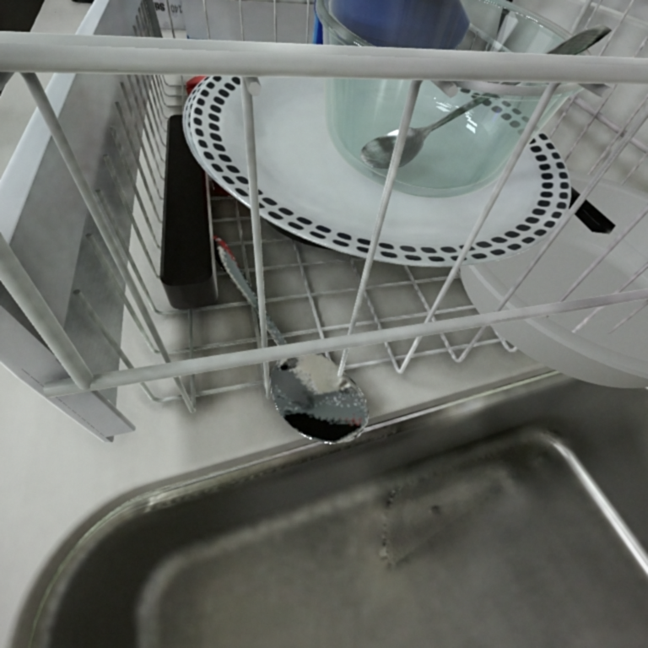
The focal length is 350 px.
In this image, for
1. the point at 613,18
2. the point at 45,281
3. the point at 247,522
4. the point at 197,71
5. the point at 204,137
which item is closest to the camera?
the point at 197,71

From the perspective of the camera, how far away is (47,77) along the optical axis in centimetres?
48.6

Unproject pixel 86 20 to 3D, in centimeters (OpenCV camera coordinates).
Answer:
(-15.7, -20.1, 23.5)

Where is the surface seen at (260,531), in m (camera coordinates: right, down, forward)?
(-0.053, 0.173, 0.296)

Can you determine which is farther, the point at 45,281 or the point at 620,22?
the point at 620,22

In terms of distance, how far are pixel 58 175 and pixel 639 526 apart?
474mm

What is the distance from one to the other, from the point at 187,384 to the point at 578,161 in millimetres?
465

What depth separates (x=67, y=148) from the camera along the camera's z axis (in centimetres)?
8.5

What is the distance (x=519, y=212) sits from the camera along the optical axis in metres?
0.226

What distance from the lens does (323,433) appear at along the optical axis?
0.607 ft

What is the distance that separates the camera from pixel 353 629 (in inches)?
10.44

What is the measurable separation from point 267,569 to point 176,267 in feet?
0.797

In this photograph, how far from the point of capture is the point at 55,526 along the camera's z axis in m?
0.175

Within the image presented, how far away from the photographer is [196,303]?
249 mm

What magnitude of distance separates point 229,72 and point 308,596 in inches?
13.03

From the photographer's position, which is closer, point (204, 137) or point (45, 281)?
point (45, 281)

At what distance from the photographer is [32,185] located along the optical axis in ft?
0.393
